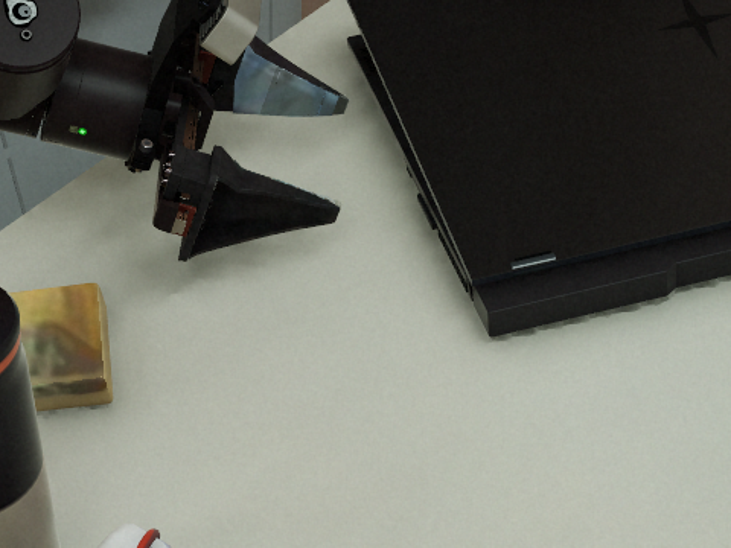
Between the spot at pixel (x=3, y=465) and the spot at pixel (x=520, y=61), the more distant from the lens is the spot at pixel (x=520, y=61).
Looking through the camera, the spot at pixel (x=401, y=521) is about 5.1 ft away.
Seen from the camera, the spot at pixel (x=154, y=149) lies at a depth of 5.5 ft.
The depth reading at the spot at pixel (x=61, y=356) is 5.4 ft.
